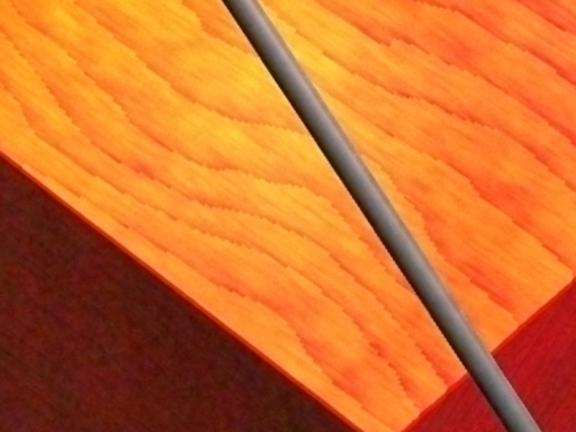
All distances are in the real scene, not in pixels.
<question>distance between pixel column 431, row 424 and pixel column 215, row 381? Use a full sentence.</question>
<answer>Measured in 3D, the distance from pixel column 431, row 424 to pixel column 215, row 381 is 3.1 centimeters.</answer>
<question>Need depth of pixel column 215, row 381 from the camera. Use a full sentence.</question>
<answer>From where the picture was taken, pixel column 215, row 381 is about 51.0 centimeters away.</answer>
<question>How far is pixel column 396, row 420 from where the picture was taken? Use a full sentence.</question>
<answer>Measured from the camera, pixel column 396, row 420 is 49.1 centimeters away.</answer>
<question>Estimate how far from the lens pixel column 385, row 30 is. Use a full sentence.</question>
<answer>Measured from the camera, pixel column 385, row 30 is 53.0 centimeters away.</answer>
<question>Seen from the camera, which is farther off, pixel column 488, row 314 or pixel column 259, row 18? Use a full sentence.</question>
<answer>Of the pair pixel column 488, row 314 and pixel column 259, row 18, the one farther out is pixel column 488, row 314.</answer>
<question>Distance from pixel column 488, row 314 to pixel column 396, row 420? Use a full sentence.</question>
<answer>As the crow flies, pixel column 396, row 420 to pixel column 488, row 314 is 2.0 centimeters.</answer>
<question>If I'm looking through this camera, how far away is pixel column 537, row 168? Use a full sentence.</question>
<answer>From the lens, pixel column 537, row 168 is about 51.6 centimeters away.</answer>
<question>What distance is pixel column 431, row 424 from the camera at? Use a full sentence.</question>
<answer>Relative to the camera, pixel column 431, row 424 sits at a depth of 49.6 centimeters.</answer>
